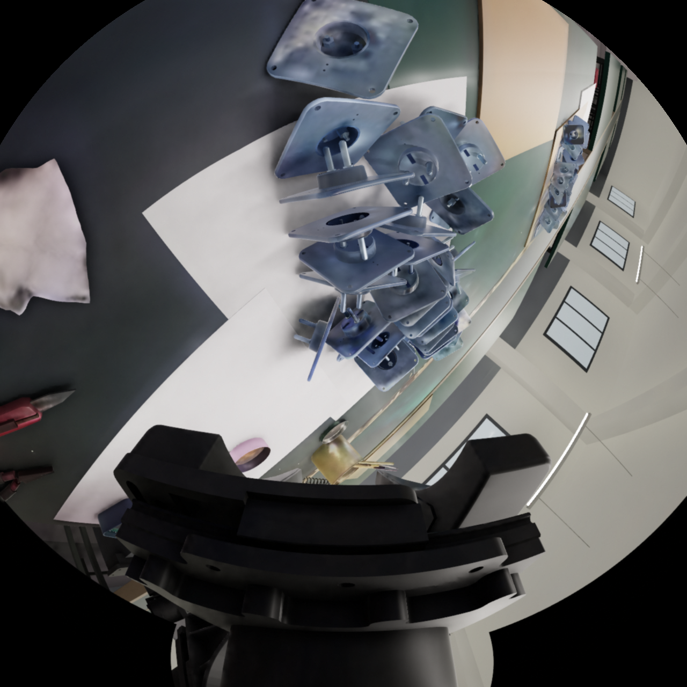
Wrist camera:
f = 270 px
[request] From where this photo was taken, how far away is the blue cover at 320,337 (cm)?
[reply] ~23.7 centimeters
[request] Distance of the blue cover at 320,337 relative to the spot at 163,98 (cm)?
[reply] ~20.9 centimeters
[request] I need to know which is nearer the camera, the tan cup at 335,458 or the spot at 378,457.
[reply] the tan cup at 335,458
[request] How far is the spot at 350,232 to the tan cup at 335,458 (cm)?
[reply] ~47.7 centimeters
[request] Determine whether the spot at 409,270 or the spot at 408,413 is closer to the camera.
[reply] the spot at 409,270
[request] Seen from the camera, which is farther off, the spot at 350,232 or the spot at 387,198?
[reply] the spot at 387,198
